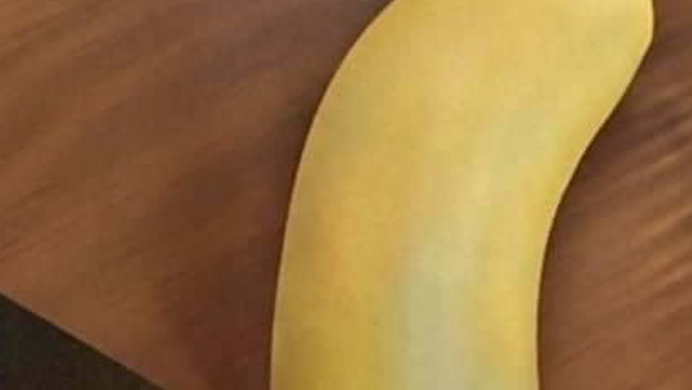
**Question:** Estimate the camera's range to pixel [623, 348]. Round it. Tell me briefly.
**Answer:** 10 centimetres, roughly.

**Question:** How far away from the viewer does pixel [689, 70] sit? Round it. Tell me briefly.
**Answer:** 10 centimetres, roughly.

**Question:** Find the depth of pixel [530, 220]. Round it. Tell me briefly.
**Answer:** 8 centimetres or so.

**Question:** Which one is farther, camera-wise: pixel [291, 71] or pixel [356, 56]? Answer in a sentence.
**Answer:** Pixel [291, 71] is the more distant one.

**Question:** please estimate depth for pixel [594, 225]
Round it. Answer in a sentence.
**Answer:** It's 10 centimetres away.

